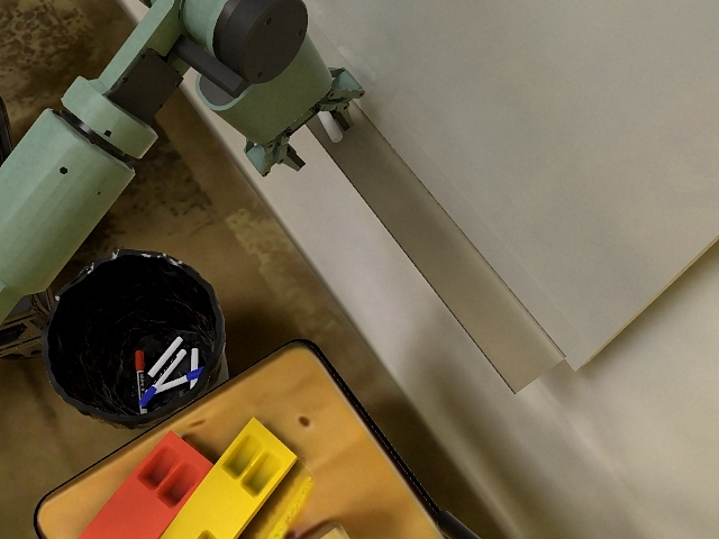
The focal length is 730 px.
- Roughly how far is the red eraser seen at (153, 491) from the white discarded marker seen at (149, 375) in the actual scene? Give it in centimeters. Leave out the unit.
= 82.9
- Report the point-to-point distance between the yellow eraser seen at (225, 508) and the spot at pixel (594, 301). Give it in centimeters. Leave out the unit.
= 37.0
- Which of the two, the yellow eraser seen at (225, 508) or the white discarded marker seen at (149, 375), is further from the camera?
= white discarded marker
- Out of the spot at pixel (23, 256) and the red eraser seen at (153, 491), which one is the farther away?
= red eraser seen at (153, 491)
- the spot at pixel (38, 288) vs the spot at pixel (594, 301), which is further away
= spot at pixel (594, 301)
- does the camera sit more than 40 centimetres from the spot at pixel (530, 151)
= yes
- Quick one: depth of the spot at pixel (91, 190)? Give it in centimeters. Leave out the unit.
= 42.3
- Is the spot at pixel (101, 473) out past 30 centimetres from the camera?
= yes
